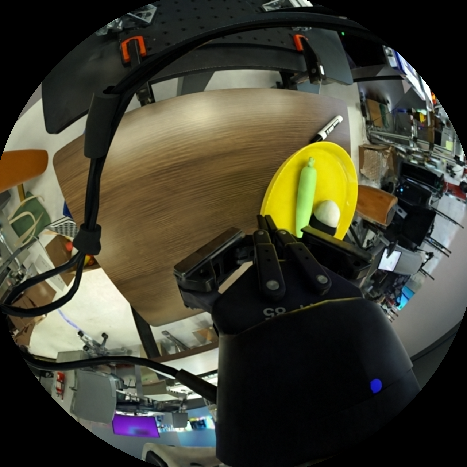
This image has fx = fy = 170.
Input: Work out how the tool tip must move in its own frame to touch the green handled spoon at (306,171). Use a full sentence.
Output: It's 0.047 metres to the right, 0.054 metres up and 0.016 metres forward in the gripper's frame.
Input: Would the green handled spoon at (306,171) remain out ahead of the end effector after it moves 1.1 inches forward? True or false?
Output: False
